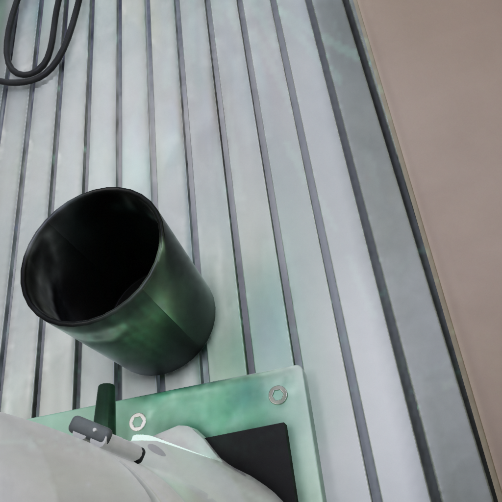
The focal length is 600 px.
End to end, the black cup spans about 12.5 centimeters.
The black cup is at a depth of 39.8 centimeters.
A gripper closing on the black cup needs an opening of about 8.4 centimeters.
